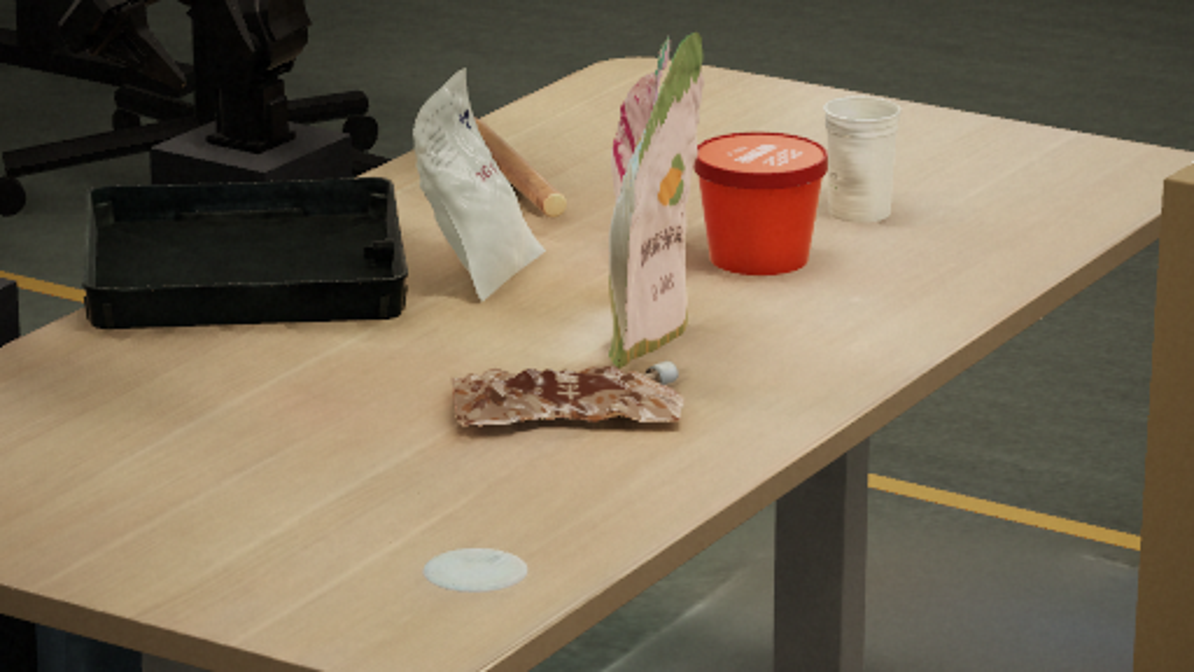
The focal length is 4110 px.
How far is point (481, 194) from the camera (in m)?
3.591
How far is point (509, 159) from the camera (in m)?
3.880
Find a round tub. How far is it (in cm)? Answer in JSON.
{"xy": [784, 234], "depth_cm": 363.3}
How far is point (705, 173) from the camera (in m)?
3.626
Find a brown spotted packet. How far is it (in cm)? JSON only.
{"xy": [535, 393], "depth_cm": 332.8}
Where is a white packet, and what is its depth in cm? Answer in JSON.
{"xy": [462, 190], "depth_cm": 357.8}
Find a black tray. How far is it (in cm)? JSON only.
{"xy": [204, 232], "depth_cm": 374.4}
